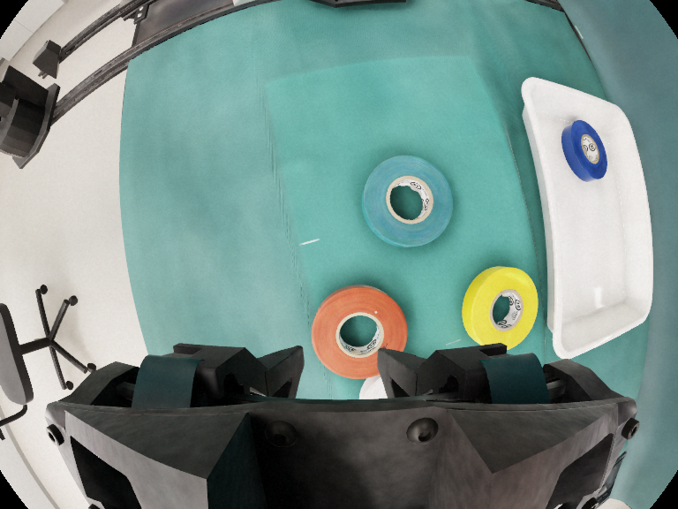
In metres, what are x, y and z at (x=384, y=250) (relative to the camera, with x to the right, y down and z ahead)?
(0.037, -0.003, 0.225)

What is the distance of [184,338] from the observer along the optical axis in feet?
0.802

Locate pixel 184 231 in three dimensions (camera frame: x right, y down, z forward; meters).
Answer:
(-0.153, -0.022, 0.244)

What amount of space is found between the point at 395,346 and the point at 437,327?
0.047 metres

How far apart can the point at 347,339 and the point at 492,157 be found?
21.5cm

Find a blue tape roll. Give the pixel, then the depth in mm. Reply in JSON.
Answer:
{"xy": [579, 159], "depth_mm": 218}

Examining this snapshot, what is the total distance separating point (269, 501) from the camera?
0.113 ft

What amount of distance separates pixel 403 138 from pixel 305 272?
0.144 metres

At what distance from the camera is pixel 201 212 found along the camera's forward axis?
244mm

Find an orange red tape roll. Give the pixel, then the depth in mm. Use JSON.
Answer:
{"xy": [330, 357], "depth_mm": 206}

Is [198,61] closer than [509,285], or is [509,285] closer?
[509,285]

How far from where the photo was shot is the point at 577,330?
8.60 inches

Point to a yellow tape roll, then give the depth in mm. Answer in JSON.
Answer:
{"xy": [523, 296], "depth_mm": 207}

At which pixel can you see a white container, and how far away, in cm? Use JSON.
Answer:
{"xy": [598, 291], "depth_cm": 23.7}

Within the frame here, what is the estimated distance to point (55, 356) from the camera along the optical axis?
2.864 ft

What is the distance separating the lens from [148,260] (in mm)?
244

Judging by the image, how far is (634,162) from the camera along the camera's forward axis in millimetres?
204

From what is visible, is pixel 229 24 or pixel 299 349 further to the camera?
pixel 229 24

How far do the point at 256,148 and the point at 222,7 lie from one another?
0.219 m

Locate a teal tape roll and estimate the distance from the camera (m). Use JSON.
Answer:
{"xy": [437, 190], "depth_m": 0.206}

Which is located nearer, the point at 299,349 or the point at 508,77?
the point at 299,349

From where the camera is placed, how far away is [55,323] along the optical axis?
864 mm
